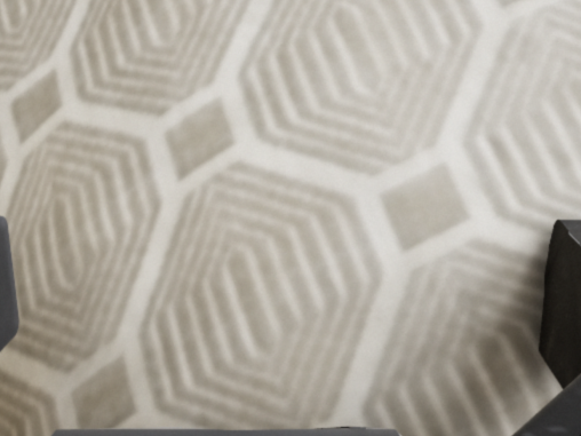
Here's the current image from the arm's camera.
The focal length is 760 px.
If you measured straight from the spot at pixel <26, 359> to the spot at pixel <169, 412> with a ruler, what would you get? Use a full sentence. distance from the spot at pixel <26, 359> to the spot at pixel <169, 412> is roughly 34 millimetres
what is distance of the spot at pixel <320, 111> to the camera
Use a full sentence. The camera's distance to the spot at pixel <320, 111> comes out to 133 millimetres.
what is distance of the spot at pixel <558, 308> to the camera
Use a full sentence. The camera is separated from the spot at pixel <558, 308> by 113 millimetres.
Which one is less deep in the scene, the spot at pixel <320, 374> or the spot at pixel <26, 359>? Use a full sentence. From the camera's viewpoint, the closer of the spot at pixel <320, 374> and the spot at pixel <26, 359> is the spot at pixel <320, 374>.
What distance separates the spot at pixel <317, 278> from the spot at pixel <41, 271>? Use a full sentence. From the spot at pixel <317, 278> to the spot at pixel <41, 271> it is 57 millimetres.
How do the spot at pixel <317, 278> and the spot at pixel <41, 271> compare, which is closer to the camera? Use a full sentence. Depth-wise, of the spot at pixel <317, 278> and the spot at pixel <41, 271>, the nearer is the spot at pixel <317, 278>.
